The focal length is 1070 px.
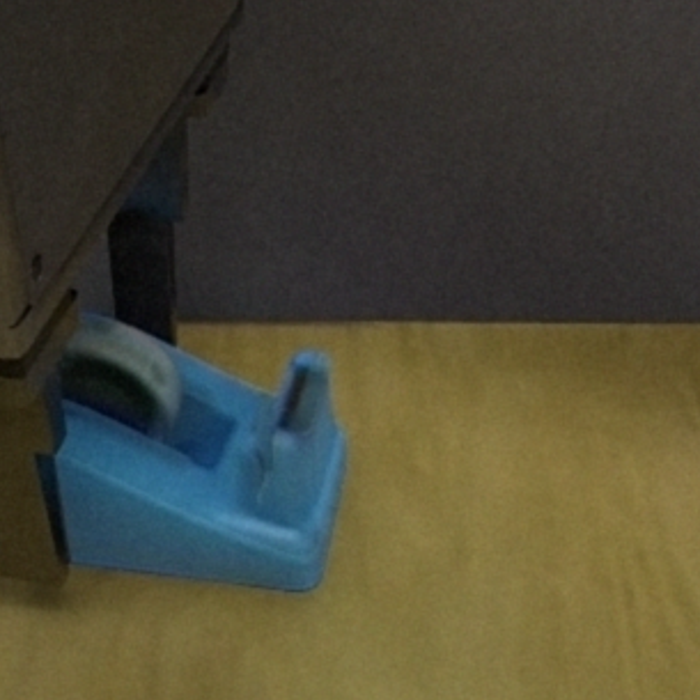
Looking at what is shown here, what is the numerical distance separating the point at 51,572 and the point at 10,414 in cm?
4.8

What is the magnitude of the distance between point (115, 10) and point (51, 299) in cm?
5.2

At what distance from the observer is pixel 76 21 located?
166 mm

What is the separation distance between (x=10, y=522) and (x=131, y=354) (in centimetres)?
5.1

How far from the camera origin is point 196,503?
24.6 centimetres

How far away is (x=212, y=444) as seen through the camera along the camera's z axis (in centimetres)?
28.0

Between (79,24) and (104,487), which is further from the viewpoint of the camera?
(104,487)

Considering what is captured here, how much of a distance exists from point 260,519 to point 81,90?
0.12 m

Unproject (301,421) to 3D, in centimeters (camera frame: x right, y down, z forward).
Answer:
(-1.1, 1.6, 24.3)

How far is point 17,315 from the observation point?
15.6 cm

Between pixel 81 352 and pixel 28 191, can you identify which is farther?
pixel 81 352

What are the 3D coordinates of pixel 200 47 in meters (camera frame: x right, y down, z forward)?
(-0.033, -0.067, 0.240)

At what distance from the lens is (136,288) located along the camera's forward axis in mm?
292

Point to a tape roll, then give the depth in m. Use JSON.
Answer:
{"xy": [99, 372], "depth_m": 0.247}

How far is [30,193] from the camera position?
0.16m

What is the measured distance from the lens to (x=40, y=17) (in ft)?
0.50

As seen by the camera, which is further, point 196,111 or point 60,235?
point 196,111

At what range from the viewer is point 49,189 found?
0.16 m
